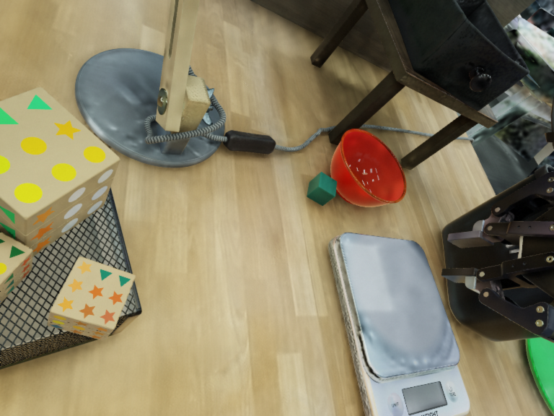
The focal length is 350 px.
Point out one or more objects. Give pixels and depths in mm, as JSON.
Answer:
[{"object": "green block", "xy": [327, 185], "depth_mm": 417}, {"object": "patterned cube", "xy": [104, 297], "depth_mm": 176}, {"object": "red bowl", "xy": [354, 159], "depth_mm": 497}, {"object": "dark wooden furniture", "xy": [328, 45], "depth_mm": 555}, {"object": "kitchen scale", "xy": [398, 280], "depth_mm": 404}]

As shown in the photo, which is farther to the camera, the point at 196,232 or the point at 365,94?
the point at 365,94

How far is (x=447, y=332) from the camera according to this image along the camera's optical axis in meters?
0.407

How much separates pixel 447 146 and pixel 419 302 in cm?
44.7

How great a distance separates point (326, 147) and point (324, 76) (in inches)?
6.49

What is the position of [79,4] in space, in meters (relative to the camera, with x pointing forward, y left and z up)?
(0.377, 0.213, 0.219)

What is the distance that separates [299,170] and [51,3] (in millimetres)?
318

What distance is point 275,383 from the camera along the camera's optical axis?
29.7 cm

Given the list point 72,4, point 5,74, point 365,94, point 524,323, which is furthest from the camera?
point 365,94

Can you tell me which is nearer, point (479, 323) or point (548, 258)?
point (548, 258)

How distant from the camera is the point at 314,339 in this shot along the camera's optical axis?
0.338 metres

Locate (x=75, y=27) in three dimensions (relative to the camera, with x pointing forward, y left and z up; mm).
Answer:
(360, 208, 185)

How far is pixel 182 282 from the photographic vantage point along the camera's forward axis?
295 mm

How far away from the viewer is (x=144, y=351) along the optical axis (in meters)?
0.256

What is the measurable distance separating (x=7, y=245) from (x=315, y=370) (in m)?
0.263

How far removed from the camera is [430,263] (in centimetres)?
50.0

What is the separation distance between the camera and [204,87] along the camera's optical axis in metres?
0.294

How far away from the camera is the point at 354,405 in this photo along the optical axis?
1.075 feet
